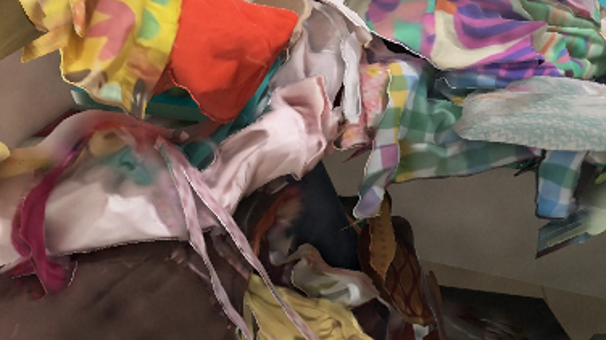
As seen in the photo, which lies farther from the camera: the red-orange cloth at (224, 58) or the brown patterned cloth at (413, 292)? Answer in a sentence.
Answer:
For the red-orange cloth at (224, 58) versus the brown patterned cloth at (413, 292), the deeper object is the brown patterned cloth.
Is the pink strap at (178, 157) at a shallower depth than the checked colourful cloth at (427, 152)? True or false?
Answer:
True
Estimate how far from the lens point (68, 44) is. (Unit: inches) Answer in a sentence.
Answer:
The camera's distance to point (68, 44) comes out to 9.4in.
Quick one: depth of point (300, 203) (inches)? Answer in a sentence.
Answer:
The camera's distance to point (300, 203) comes out to 19.2in.
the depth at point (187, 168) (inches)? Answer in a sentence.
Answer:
The camera is separated from point (187, 168) by 12.9in.
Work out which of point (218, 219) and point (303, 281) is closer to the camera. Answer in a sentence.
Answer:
Comparing point (218, 219) and point (303, 281), the smaller distance from the camera belongs to point (218, 219).
